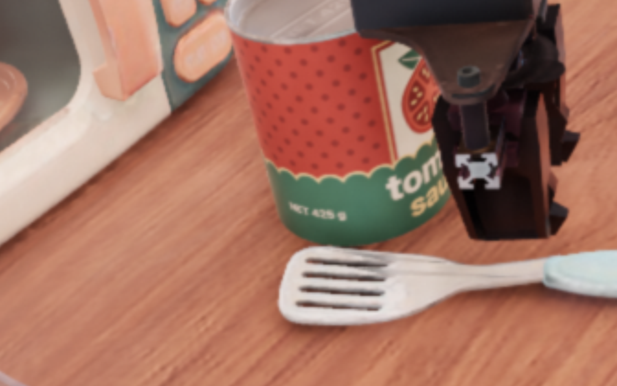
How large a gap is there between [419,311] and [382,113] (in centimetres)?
6.4

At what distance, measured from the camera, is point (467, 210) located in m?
0.307

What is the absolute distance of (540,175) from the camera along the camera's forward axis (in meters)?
0.292

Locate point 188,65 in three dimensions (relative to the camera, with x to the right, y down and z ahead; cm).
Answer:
(-5.2, -5.5, 47.7)

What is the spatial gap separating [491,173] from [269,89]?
4.01 inches

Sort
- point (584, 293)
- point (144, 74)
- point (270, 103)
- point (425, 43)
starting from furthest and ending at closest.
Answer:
point (144, 74) > point (270, 103) > point (584, 293) > point (425, 43)

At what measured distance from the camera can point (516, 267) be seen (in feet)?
1.147

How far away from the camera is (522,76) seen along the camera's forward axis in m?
0.283

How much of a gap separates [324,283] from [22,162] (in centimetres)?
13.9

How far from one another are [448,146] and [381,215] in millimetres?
85

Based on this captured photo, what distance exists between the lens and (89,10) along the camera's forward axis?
17.13 inches

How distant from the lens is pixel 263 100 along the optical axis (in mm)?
361

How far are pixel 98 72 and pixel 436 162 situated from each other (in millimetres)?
146

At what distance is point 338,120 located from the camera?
353 millimetres

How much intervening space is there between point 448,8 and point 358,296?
0.105m

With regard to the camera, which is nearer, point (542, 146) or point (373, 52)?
point (542, 146)

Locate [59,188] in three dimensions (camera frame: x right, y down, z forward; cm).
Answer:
(-9.9, -0.2, 43.7)

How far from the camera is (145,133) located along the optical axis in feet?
1.536

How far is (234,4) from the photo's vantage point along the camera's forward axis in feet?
1.222

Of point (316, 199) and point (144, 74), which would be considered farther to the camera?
point (144, 74)

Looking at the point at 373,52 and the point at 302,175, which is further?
the point at 302,175

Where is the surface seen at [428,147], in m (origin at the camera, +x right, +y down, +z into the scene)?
(0.040, -0.015, 0.374)

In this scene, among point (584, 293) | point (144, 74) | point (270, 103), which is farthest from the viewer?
point (144, 74)
